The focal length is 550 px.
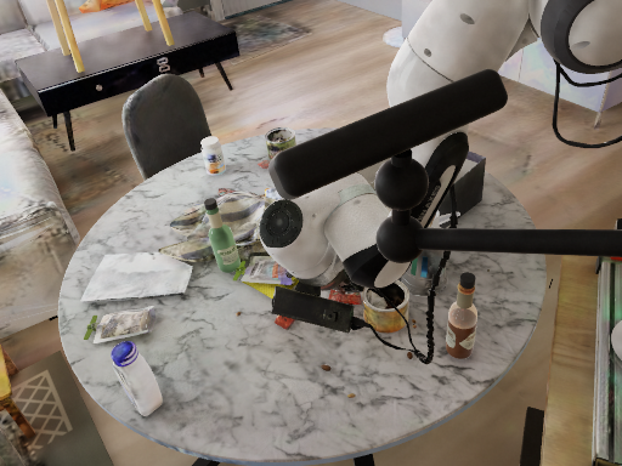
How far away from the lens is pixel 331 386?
3.025 feet

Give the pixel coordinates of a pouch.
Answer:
(122,325)

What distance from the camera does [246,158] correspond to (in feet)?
5.04

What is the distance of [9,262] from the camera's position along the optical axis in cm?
180.6

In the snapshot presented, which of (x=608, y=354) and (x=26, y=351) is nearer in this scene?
(x=608, y=354)

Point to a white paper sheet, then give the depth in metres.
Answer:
(152, 272), 1.173 metres

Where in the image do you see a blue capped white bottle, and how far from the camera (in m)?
(147, 391), 0.871 m

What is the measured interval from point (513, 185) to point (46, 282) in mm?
2041

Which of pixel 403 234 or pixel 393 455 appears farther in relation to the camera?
pixel 393 455

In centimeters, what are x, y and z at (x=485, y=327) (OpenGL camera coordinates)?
(31.6, -17.1, -99.0)

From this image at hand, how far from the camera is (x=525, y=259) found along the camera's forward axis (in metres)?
1.12

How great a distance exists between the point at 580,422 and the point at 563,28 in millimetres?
634

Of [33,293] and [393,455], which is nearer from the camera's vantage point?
[393,455]

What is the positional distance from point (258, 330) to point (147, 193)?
602mm

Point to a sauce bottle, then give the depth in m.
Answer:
(459, 316), 0.877 m

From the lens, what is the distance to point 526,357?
181.8cm

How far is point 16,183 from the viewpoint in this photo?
89.75 inches

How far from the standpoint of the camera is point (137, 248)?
126.6cm

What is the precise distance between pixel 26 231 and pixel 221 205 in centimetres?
88.7

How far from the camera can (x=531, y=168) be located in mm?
2673

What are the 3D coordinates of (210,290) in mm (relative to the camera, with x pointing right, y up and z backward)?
(-208, -120, -1132)

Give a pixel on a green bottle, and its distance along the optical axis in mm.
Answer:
(224, 248), 1119 mm
